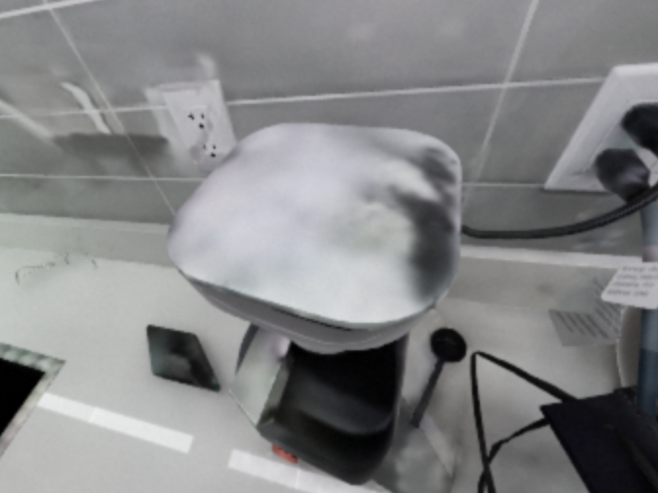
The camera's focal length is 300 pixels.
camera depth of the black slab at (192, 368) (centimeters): 40.4
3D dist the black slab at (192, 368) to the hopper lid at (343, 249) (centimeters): 39.6
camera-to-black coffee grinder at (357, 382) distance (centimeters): 19.3
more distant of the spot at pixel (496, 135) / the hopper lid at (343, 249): spot at pixel (496, 135)
